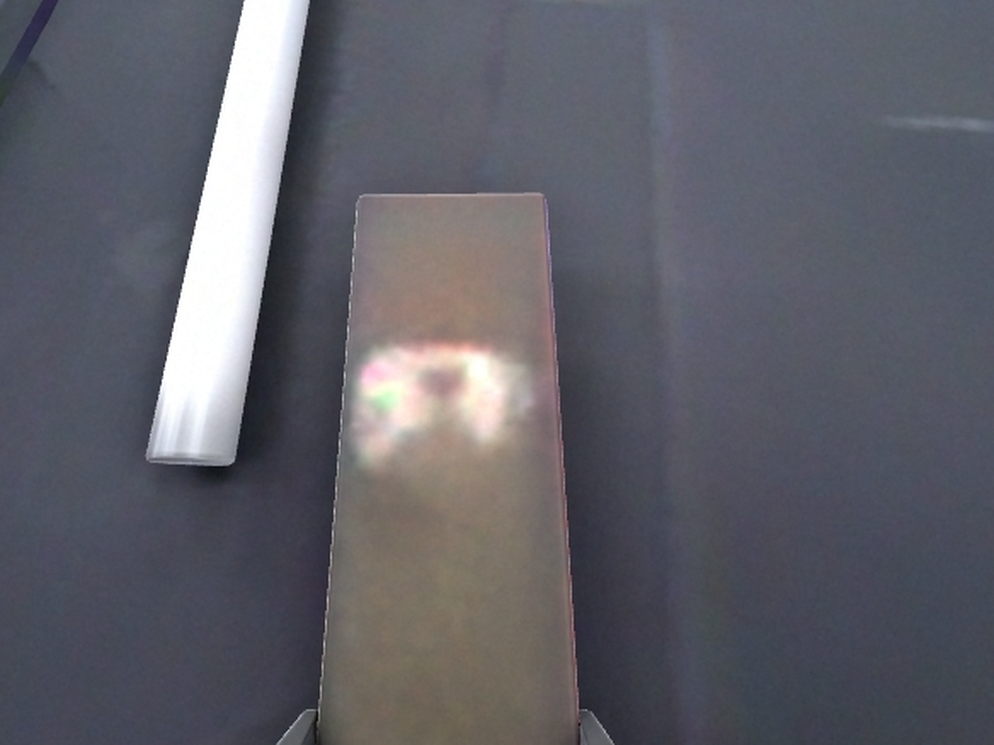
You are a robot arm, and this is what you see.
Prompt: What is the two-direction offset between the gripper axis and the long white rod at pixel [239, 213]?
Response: Needs 6.6 cm left and 10.5 cm up to point at the long white rod.

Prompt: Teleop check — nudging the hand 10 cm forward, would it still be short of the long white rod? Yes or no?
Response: no

